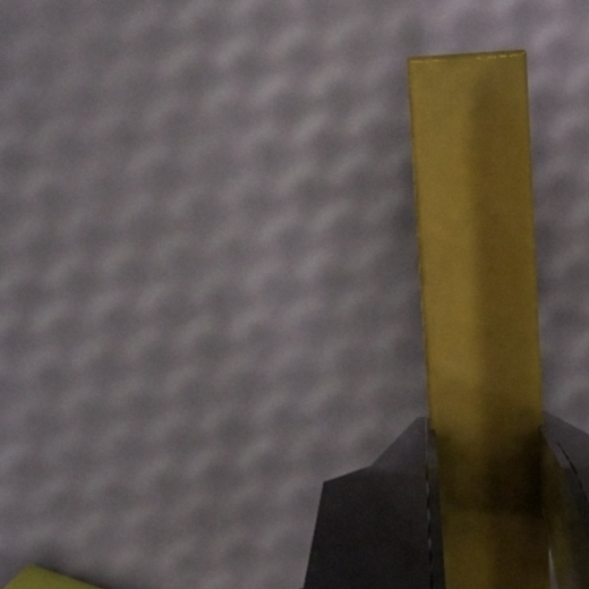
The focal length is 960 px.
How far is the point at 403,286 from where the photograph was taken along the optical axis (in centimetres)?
17.0

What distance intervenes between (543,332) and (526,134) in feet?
0.190

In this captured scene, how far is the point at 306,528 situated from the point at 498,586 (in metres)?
0.057

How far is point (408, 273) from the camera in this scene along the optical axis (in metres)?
0.170

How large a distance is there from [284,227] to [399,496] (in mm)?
82

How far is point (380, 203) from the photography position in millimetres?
170

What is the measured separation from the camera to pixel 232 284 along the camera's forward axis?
17.4 centimetres

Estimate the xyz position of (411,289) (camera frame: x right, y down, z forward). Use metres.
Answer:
(0.021, -0.001, 0.170)

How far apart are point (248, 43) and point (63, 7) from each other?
32 mm

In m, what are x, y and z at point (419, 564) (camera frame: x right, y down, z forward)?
(0.011, 0.024, 0.085)

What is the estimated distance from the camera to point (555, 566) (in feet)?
0.368

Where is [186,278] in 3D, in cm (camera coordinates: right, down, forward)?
(-1.9, -0.3, 17.5)

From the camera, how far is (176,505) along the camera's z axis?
0.588 ft

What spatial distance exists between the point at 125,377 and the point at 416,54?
77 millimetres

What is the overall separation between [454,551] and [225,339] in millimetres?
65

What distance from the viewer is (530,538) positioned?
124 mm

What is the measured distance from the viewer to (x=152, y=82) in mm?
172

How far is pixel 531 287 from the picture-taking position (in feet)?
0.396
